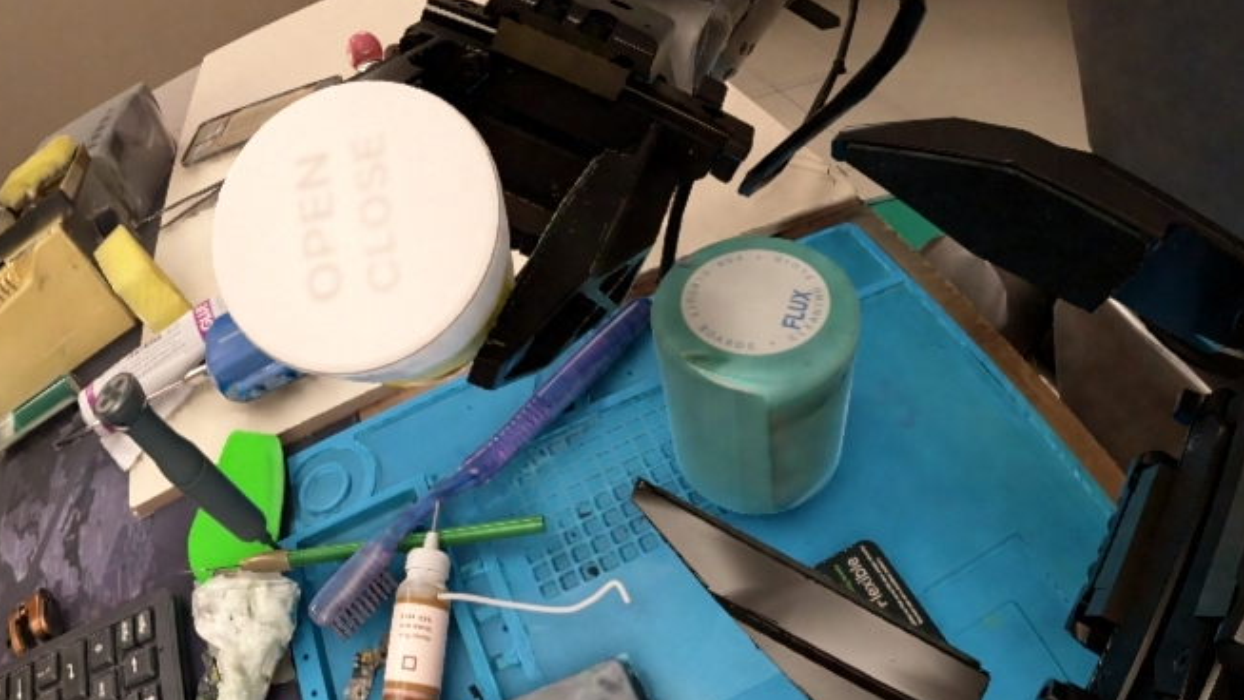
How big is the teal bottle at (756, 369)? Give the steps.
Physical span ≈ 9.2 cm
Opposite edges: (756, 236), (756, 513)
Span in the image = 513 - 236 = 277 px
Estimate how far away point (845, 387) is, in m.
0.213
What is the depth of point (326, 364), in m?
0.071
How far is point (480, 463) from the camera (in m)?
0.259
